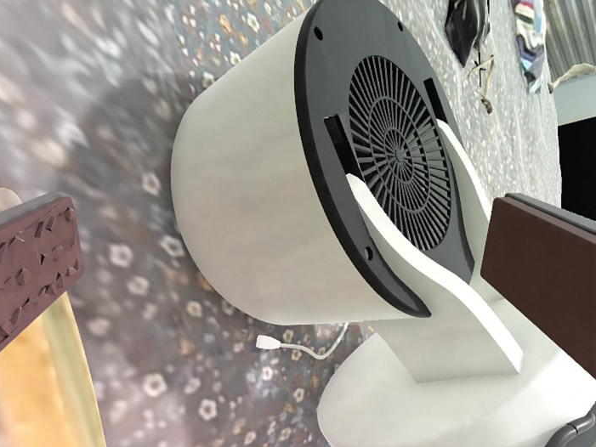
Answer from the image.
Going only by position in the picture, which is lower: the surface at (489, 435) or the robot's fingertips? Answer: The surface at (489, 435) is lower in the picture.
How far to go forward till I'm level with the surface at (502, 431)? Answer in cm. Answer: The gripper's remaining advance to be level with the surface at (502, 431) is 7.6 cm.
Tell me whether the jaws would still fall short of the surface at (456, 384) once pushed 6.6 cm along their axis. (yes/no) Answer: yes
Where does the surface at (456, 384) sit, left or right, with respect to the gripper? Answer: To center on the surface at (456, 384), the arm must translate right.
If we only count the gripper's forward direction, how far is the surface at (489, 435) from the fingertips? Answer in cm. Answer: Along where the gripper points, the separation between its tips and the surface at (489, 435) is 7.6 cm.
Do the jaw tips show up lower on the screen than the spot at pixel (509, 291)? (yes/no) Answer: No.
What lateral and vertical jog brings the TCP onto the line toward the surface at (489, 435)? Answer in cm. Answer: Depth aside, aligning with the surface at (489, 435) needs a move of 10.7 cm to the right and 13.2 cm down.
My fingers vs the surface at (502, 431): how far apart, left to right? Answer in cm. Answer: The left/right displacement of the surface at (502, 431) relative to the tool tip is 11.4 cm to the right.
